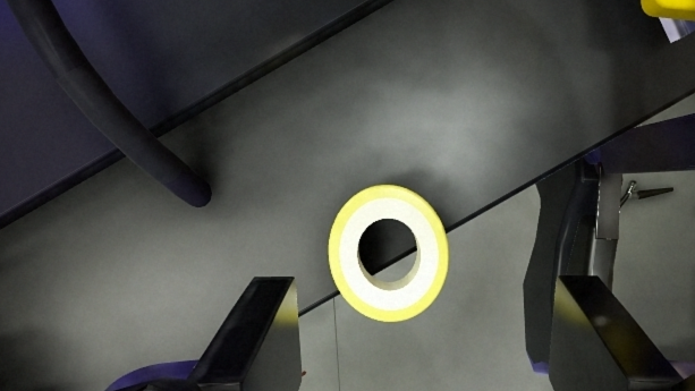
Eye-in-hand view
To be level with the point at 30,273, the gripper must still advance 7.5 centimetres.
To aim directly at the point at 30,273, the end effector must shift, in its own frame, down.
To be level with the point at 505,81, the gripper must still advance 9.3 centimetres.
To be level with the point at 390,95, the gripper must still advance 9.1 centimetres.
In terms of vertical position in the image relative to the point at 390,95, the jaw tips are further down.
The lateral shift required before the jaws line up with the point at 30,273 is 12.3 centimetres to the left.
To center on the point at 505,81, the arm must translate right.
